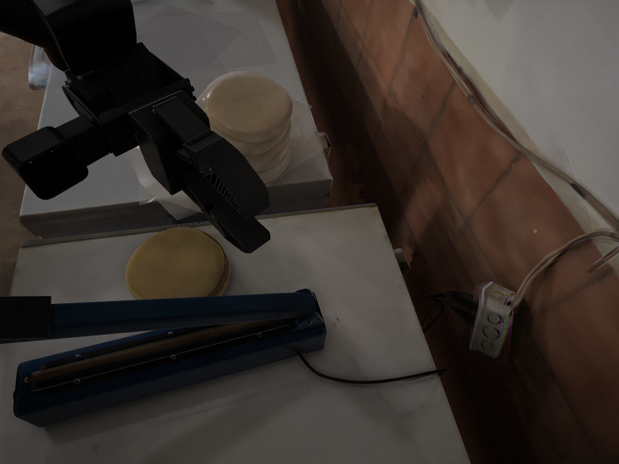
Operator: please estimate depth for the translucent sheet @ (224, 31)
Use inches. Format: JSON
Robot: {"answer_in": 38.6}
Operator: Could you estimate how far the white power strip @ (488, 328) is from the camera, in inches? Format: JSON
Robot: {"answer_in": 23.6}
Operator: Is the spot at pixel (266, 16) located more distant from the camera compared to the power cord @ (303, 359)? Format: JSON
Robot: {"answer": true}
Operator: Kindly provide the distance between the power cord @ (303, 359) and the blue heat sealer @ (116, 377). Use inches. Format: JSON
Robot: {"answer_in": 9.3}
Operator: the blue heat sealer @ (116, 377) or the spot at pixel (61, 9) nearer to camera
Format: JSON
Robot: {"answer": "spot at pixel (61, 9)"}
